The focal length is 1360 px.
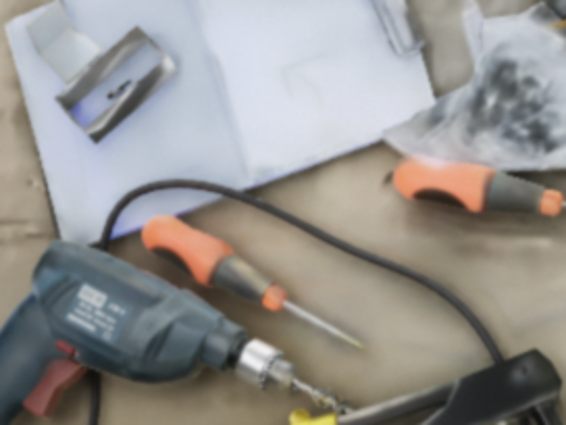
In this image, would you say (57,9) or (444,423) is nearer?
(444,423)

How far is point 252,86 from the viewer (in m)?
1.037

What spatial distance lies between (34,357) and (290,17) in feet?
1.058

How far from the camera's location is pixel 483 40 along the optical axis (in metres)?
1.002

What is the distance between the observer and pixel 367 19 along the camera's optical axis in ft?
3.405

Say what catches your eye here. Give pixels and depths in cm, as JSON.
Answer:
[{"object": "yellow handled rivet gun", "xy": [475, 411], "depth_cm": 88.2}, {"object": "blue grey power drill", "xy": [142, 346], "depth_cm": 92.2}, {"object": "metal tube offcut", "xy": [82, 90], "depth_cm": 106.1}]

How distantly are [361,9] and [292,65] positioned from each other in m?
0.069

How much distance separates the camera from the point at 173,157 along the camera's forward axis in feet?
3.384

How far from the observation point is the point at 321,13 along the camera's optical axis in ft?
3.442

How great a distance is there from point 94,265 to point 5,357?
0.286 ft

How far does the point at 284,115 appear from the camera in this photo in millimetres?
1021

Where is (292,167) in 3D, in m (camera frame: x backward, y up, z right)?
(-1.006, 0.033, 0.007)

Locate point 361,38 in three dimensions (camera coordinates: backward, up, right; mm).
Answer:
(-1032, 132, 59)

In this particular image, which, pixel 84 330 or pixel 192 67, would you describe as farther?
pixel 192 67

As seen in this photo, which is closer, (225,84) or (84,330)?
(84,330)

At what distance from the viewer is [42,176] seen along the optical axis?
1.058 meters

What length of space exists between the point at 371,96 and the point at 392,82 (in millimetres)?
19

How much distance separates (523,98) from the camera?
0.970m
